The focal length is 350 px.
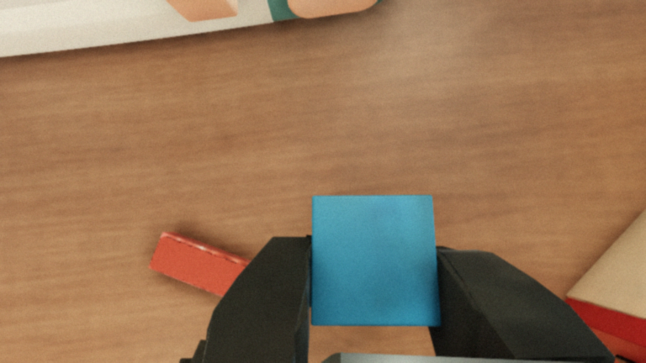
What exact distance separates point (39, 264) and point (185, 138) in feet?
0.274

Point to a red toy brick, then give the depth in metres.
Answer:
(215, 261), 0.137 metres

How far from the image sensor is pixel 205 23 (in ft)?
0.484

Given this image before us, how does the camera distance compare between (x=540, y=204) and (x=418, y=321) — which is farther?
(x=540, y=204)

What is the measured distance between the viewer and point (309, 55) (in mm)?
159

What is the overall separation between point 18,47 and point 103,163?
2.30 inches

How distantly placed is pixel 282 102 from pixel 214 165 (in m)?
0.041

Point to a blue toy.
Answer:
(372,246)

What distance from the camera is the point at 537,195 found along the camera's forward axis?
0.147 meters

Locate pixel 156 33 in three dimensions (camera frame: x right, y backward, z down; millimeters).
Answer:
(-72, -150, -64)

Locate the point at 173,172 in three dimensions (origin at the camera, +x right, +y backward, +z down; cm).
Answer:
(-6.7, -15.5, -0.4)

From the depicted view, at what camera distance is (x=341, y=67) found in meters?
0.158

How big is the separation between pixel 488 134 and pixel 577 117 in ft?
0.129

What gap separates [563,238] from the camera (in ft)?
0.472

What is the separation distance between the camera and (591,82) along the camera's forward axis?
0.152 m

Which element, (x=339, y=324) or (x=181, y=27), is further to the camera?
(x=181, y=27)

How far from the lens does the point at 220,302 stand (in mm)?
61

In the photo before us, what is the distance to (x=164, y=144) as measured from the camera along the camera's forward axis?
15.7 centimetres

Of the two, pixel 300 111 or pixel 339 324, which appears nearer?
pixel 339 324
